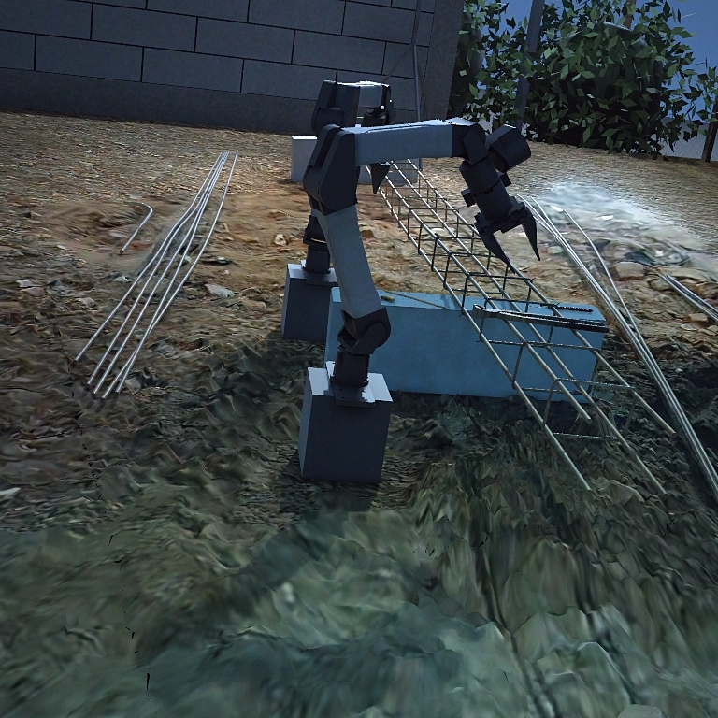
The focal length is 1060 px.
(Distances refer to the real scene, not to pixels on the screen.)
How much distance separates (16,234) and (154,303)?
77.0cm

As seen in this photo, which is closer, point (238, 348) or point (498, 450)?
point (498, 450)

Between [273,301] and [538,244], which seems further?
[538,244]

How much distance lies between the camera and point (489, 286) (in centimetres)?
343.8

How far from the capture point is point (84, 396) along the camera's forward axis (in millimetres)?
2085

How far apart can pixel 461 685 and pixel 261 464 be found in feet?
2.235

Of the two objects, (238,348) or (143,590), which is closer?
(143,590)

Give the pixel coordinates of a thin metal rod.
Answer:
(168, 235)

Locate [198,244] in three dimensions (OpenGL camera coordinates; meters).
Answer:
(-0.509, 0.364, -3.357)

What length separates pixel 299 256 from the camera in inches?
138.25

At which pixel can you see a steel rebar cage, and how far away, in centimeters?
(437, 239), 255.6 centimeters

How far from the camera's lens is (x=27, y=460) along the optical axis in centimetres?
181.6

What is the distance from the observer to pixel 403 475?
193.8 cm

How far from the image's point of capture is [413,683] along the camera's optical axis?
130.1cm

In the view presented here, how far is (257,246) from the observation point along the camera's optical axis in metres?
3.595

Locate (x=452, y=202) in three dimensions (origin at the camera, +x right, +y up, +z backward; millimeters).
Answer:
(418, 705, -4757)

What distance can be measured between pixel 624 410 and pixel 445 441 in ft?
1.816

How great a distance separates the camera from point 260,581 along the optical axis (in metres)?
1.498

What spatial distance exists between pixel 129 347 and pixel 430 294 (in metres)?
0.683
